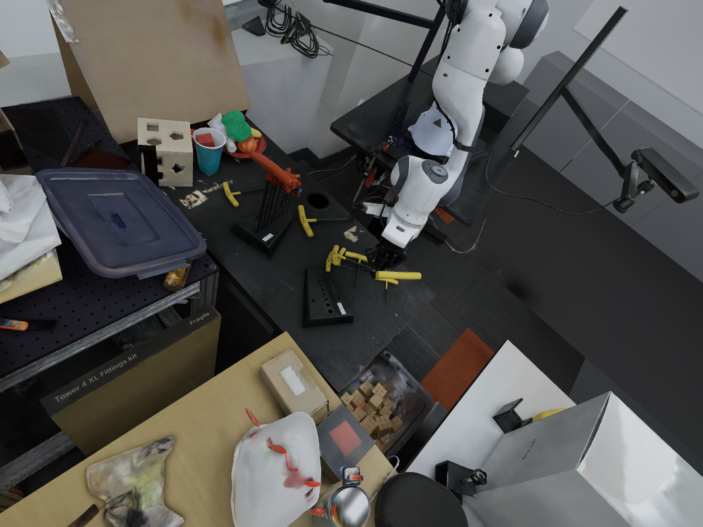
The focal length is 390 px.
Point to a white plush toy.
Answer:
(260, 460)

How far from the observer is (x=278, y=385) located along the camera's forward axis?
0.893 metres

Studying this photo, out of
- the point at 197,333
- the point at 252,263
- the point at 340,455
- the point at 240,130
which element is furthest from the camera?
the point at 240,130

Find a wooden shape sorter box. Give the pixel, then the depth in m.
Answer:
[168,147], 1.113 m

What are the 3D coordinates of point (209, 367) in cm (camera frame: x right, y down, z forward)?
(-48.6, 35.5, 132.7)

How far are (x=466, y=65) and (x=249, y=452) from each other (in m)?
0.860

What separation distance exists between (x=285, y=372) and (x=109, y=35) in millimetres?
1086

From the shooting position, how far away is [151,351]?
3.230 feet

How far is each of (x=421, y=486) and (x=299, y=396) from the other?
0.328 metres

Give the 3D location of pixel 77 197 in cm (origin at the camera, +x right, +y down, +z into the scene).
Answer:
(-64.0, -15.5, 90.7)

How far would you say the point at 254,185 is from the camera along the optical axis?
1.329m

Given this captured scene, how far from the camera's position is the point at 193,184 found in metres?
1.245

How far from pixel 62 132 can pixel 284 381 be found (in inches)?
37.01

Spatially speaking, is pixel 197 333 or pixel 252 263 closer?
pixel 197 333

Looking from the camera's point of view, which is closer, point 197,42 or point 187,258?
point 187,258

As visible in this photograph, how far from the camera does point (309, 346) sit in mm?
1050

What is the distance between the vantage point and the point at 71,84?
3.970ft

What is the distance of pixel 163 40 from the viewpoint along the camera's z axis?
1.226 m

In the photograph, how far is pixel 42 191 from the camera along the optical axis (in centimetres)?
84.8

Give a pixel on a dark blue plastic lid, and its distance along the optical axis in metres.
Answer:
[106, 233], 0.873 metres
